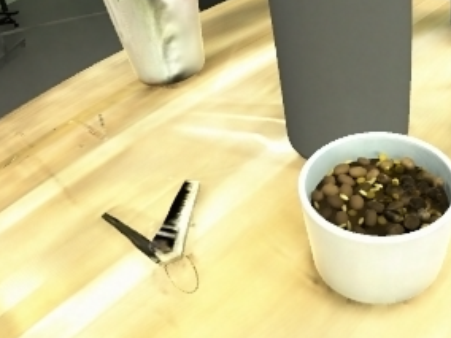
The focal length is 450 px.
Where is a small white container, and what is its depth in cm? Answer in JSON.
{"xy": [405, 264], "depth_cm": 19.8}
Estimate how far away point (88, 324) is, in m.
0.24
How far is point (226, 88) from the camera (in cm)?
43.3
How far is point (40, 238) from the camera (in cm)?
29.7
